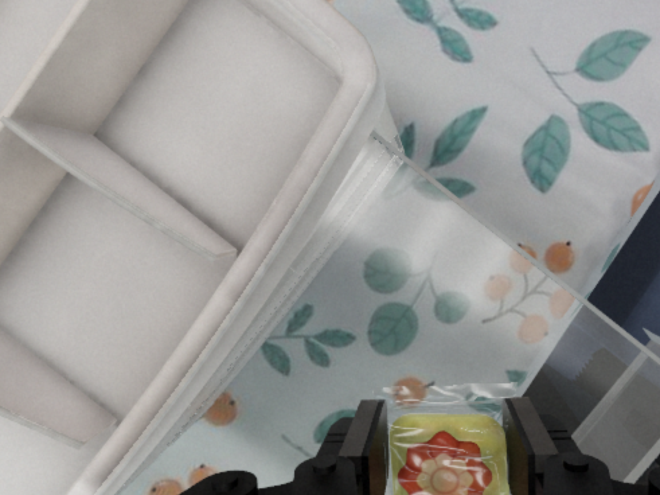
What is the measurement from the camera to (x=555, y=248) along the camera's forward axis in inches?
12.50

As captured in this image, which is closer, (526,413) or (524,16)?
(526,413)

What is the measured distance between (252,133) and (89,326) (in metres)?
0.070

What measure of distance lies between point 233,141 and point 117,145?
1.23 inches

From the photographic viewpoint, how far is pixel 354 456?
0.380ft

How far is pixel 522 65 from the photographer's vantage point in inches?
12.33

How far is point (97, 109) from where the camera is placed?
14.9cm

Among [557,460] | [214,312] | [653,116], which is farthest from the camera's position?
[653,116]

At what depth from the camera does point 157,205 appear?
14.0 cm

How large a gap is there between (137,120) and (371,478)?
0.109 meters

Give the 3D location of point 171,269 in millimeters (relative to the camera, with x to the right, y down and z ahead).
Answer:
(-42, 6, 155)

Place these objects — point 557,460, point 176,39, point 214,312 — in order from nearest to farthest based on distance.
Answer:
point 557,460 < point 214,312 < point 176,39

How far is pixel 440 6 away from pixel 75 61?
0.246 metres

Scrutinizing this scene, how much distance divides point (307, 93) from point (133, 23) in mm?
43

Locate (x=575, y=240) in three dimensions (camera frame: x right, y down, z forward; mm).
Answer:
(150, -4, 315)

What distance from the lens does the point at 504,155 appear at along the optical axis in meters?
0.319

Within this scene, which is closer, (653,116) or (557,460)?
(557,460)

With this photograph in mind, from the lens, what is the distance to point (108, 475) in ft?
0.449

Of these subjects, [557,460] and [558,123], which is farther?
[558,123]

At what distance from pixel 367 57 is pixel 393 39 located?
0.224 m

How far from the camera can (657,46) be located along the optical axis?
0.299 meters

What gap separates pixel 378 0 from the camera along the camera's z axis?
0.325m

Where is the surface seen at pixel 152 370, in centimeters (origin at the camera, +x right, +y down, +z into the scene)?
(-4.8, 3.4, 15.8)
